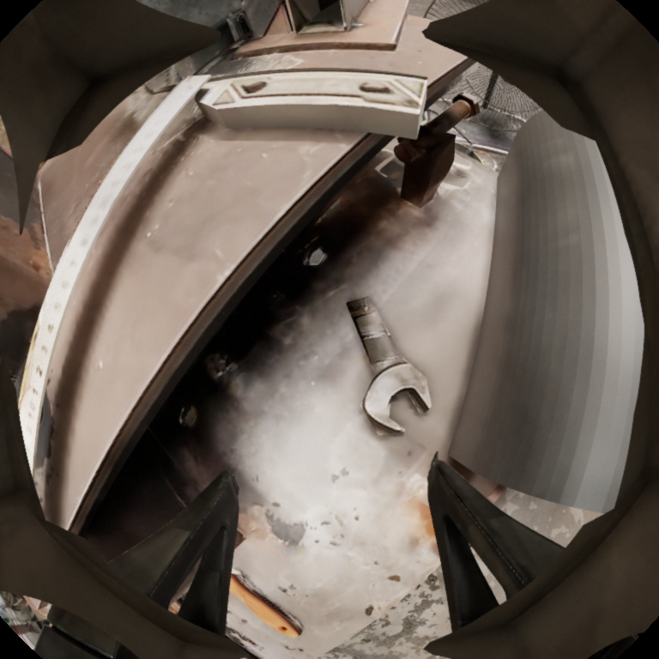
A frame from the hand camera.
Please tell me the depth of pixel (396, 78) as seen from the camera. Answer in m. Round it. 0.10
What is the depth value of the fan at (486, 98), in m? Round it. 0.90
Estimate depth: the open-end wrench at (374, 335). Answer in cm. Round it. 26
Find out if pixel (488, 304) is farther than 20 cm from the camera yes
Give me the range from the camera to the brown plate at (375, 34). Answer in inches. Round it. 5
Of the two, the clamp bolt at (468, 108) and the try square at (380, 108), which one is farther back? clamp bolt
